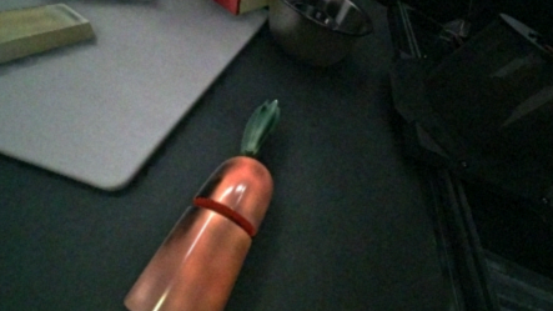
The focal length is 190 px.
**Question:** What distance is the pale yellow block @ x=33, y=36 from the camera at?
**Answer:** About 5.0 inches.

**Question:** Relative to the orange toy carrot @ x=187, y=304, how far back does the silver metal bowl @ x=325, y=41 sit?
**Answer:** 5.2 inches more distance.

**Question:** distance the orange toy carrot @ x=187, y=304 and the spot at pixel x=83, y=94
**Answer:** Looks like 5.5 inches.

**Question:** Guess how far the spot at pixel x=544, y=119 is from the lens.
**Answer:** Approximately 5.5 inches.

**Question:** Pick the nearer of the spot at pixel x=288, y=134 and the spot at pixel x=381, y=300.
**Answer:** Closer: the spot at pixel x=381, y=300

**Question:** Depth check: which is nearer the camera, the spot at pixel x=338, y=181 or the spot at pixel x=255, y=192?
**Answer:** The spot at pixel x=255, y=192.

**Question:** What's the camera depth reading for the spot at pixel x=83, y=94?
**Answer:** Estimated at 4.9 inches.

